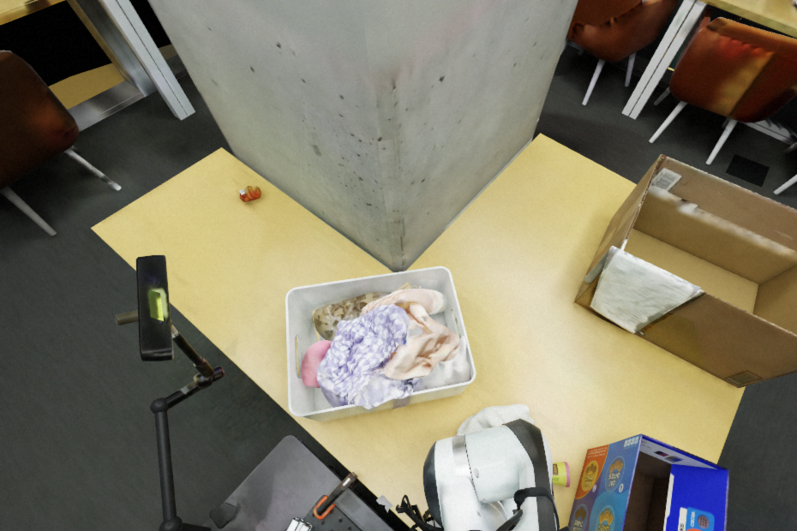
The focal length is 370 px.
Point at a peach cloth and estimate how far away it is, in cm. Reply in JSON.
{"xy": [422, 349], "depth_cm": 71.4}
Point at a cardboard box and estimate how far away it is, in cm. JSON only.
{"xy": [744, 280], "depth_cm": 109.9}
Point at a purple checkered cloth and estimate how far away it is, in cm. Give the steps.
Position in the image: (387, 326)
Endpoints: (358, 316), (372, 408)
Span in the image = √((372 - 358)² + (408 - 316)²) = 93 px
Physical span ≈ 19.9 cm
Depth = focal length × physical span / span in the image = 370 × 19.9 / 93 = 79.2 cm
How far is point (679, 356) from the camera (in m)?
0.974
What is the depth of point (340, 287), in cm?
87.1
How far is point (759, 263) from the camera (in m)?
1.039
